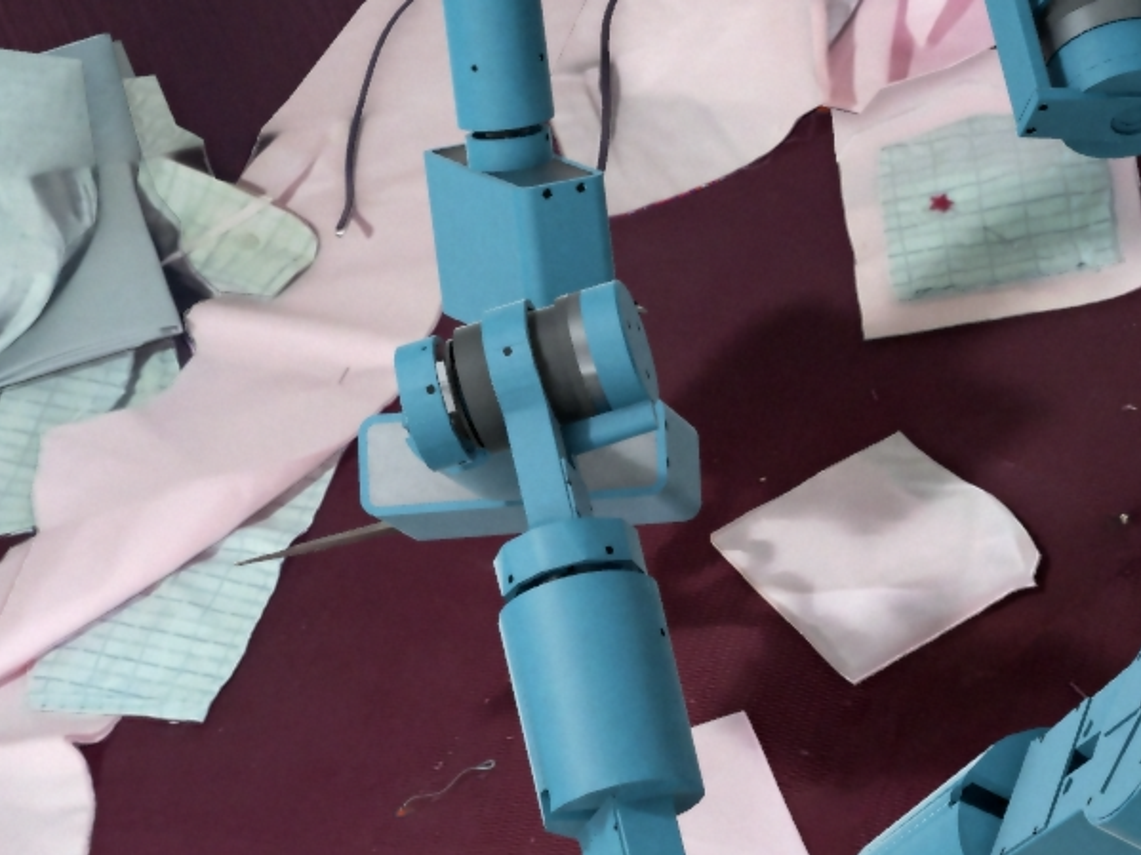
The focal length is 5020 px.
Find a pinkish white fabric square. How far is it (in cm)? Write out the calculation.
Position in the image: (900, 564)
Endpoints: (778, 611), (990, 494)
Apparent span = √((990 − 778)² + (611 − 494)²) = 242 px
True span ≈ 12.5 cm
Distance from the camera = focal length × true span / apparent span = 5020 × 12.5 / 242 = 259.3 cm
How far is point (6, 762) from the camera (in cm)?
253.4
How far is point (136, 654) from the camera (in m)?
2.577
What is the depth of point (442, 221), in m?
2.498
